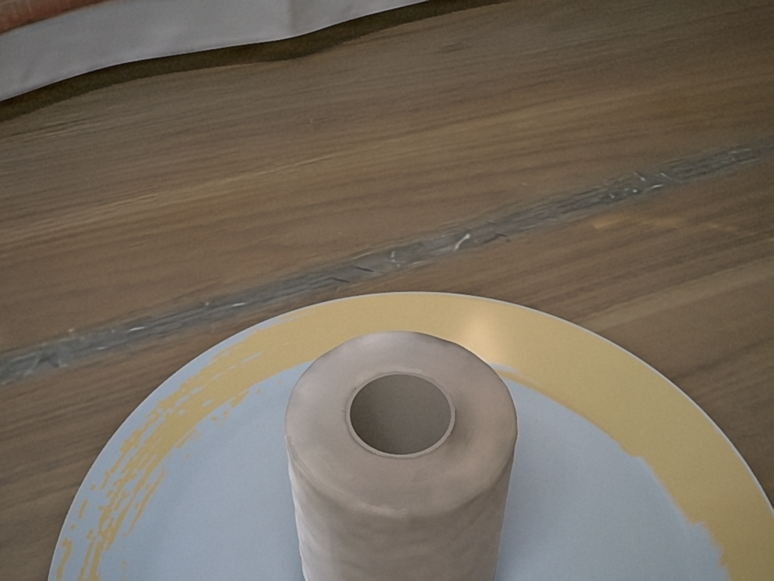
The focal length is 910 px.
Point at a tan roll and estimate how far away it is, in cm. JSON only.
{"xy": [379, 411], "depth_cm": 30.2}
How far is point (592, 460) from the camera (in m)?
0.37
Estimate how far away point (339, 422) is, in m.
0.28
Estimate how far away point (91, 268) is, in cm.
45.5
